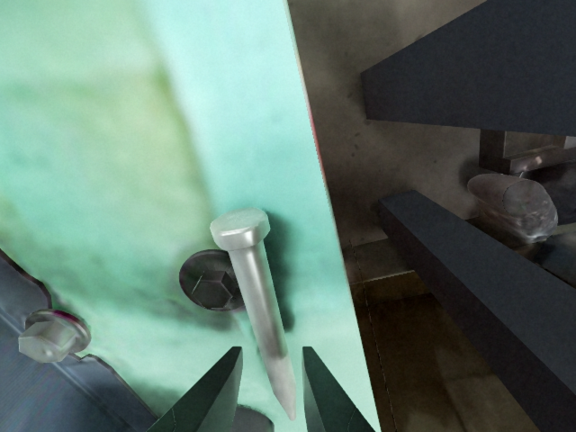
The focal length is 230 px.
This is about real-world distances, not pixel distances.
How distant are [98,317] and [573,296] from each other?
0.619 metres

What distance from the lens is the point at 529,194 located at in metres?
0.636

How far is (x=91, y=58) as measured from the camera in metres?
0.064

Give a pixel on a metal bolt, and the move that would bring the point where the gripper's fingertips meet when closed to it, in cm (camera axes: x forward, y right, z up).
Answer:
(40, 330), offset (-0.1, -9.8, 1.2)

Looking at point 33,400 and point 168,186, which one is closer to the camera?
point 168,186

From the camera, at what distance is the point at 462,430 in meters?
0.488

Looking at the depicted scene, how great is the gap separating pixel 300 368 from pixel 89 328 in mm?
105

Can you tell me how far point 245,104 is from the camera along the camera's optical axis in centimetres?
6.8

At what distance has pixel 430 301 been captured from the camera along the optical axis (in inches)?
30.71

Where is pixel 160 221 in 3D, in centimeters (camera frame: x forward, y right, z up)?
(8.5, -4.7, -0.2)

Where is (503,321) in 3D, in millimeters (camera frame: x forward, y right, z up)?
(368, 348, -171)

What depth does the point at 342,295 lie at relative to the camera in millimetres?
98

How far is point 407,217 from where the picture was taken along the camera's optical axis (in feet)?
2.359

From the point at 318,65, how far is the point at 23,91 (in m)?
0.798

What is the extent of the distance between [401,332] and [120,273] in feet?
2.703

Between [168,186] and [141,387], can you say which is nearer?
[168,186]

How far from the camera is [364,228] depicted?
3.107ft

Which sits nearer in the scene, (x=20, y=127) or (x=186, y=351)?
(x=20, y=127)
